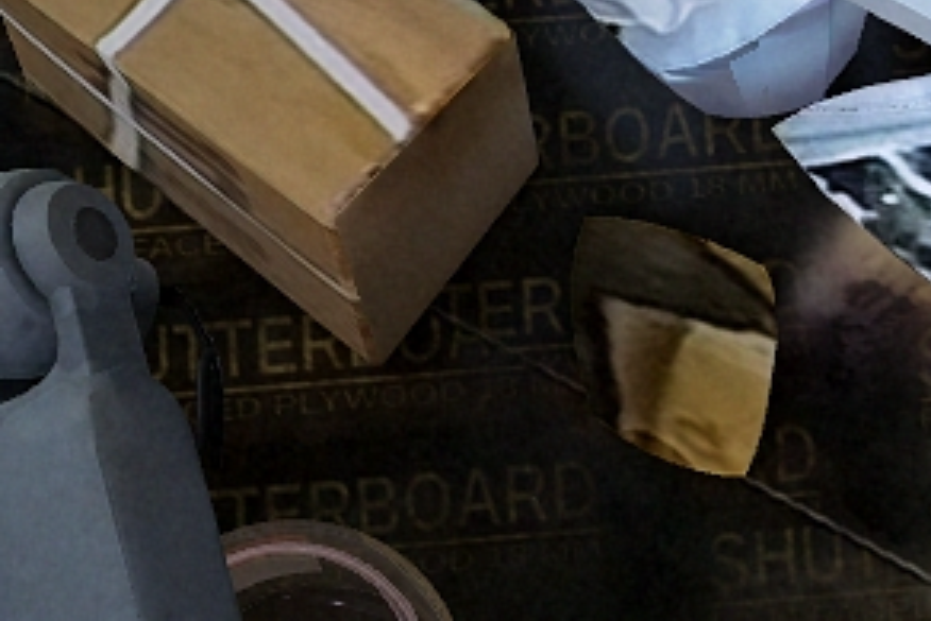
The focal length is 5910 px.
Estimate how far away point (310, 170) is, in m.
3.010
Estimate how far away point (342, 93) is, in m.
3.027
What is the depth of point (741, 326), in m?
3.189
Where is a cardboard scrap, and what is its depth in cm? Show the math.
Location: (683, 300)
Edge pixels: (650, 452), (687, 232)
Size in the image = √((687 − 650)² + (452 − 232)²) = 223 px
Actual size ≈ 12.0 cm
Distance = focal length × actual size ÷ size in the image = 5910 × 12.0 ÷ 223 = 318.0 cm
